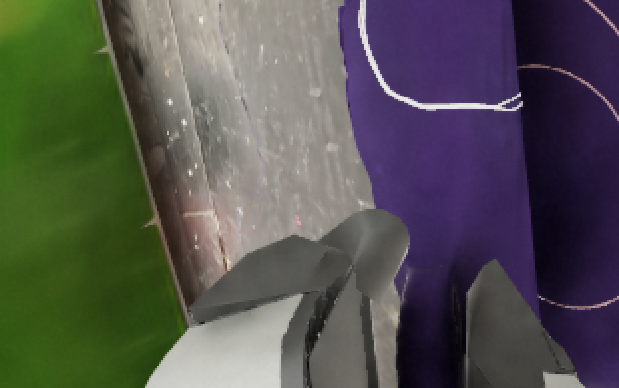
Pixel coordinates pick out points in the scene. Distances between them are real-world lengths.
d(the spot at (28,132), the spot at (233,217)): 0.08 metres.
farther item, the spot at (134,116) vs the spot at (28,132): The spot at (134,116).
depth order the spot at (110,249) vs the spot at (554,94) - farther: The spot at (110,249).
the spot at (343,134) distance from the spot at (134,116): 0.12 metres.
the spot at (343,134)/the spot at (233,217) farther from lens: The spot at (233,217).
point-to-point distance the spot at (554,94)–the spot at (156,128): 0.19 metres.
